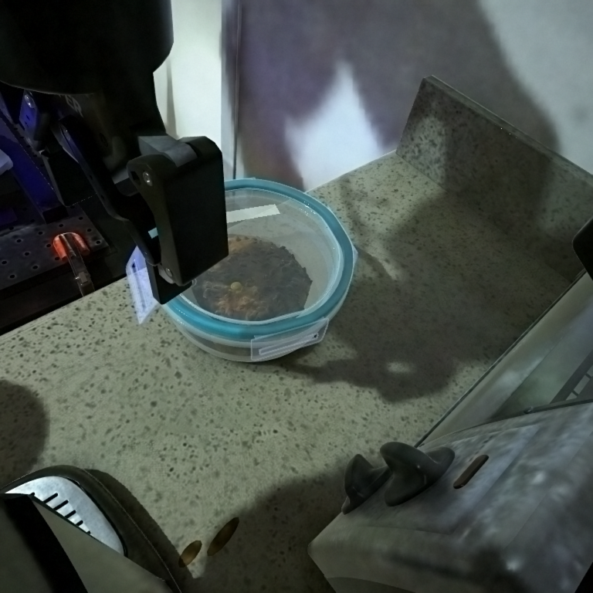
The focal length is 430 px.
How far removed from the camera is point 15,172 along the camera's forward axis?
57.5cm

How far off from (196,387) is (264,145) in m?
0.610

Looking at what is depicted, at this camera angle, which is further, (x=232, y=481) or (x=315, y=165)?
(x=315, y=165)

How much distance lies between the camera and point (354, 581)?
211 mm

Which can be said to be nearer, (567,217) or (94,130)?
(94,130)

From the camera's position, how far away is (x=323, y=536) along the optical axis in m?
0.239

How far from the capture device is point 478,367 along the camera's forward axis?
40.3cm

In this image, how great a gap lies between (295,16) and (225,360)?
0.535 m

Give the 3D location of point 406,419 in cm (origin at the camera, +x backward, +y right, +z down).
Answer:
(-36.3, 9.2, 10.3)

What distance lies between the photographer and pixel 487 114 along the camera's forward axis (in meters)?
0.474

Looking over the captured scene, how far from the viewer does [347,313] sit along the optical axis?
1.376 feet

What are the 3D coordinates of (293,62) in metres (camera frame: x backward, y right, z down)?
(-0.677, -0.004, -0.366)

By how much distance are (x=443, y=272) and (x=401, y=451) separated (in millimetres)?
314

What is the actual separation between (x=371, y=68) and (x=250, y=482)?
1.721 feet

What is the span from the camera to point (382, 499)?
205 millimetres

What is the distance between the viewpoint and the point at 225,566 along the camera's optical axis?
28.4 centimetres

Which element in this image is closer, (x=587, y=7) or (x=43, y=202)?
(x=587, y=7)

